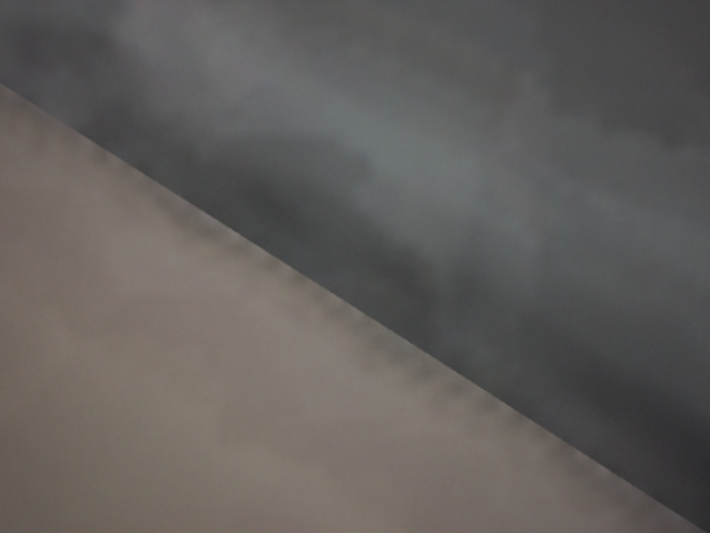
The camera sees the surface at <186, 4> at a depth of 405 mm.
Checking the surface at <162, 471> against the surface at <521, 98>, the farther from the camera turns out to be the surface at <521, 98>.
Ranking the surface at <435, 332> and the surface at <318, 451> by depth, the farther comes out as the surface at <435, 332>.
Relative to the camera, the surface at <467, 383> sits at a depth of 302 mm.
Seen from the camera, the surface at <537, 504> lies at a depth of 277 mm.
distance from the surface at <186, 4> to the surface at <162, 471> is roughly 186 mm
